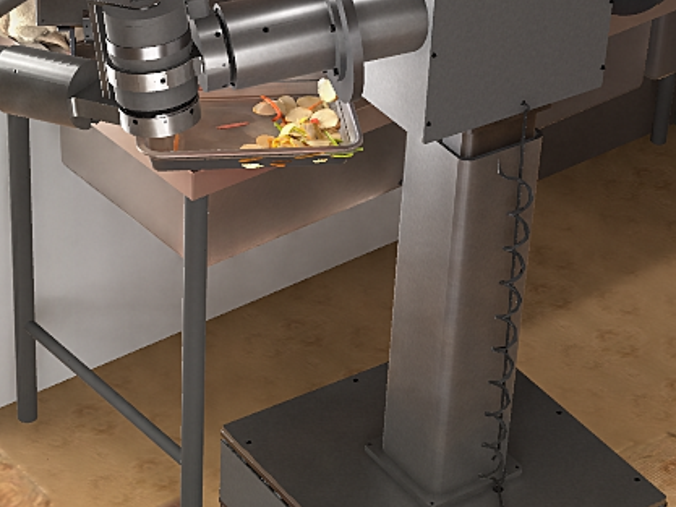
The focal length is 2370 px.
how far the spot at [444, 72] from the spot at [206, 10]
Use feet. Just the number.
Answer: 1.1
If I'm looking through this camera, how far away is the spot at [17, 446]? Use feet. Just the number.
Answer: 14.6
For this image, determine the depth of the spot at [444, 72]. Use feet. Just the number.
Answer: 10.6
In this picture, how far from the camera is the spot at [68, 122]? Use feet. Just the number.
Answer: 10.6
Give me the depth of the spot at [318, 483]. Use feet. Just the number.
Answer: 12.3
